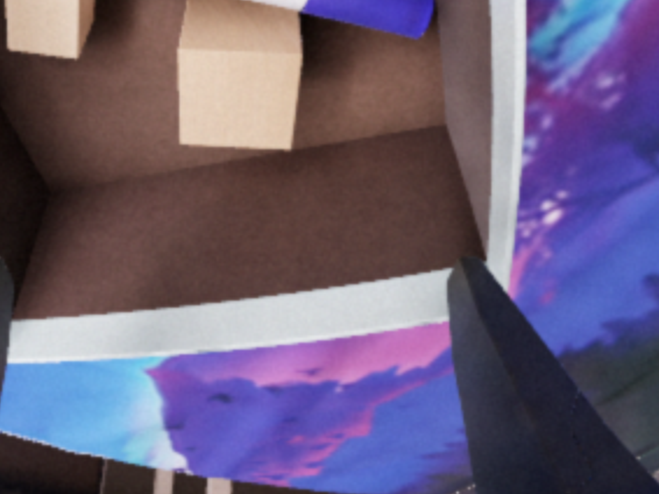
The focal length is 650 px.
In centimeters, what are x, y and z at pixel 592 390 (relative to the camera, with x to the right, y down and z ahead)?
(16.9, 9.6, 39.1)

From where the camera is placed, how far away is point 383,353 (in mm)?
322

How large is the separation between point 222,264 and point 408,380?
0.193m

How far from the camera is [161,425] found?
14.97 inches

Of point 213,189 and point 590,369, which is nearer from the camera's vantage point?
point 213,189

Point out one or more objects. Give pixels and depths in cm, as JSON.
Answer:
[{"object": "wooden block", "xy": [245, 78], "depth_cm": 14.9}]

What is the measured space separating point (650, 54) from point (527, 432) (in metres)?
0.150

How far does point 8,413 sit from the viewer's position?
14.73 inches

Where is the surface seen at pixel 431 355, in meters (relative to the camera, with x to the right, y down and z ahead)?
(0.053, 0.056, 0.329)

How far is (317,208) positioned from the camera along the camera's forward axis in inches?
7.61

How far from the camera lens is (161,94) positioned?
18.8cm

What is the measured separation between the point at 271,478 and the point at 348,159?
13.11 inches

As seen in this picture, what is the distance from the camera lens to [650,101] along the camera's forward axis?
0.208 meters

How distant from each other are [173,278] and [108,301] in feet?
0.068

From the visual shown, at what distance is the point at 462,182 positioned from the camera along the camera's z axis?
0.190 meters

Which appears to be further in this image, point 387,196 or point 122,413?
point 122,413

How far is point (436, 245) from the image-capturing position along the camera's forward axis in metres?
0.179

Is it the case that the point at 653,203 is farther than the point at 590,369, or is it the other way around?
the point at 590,369
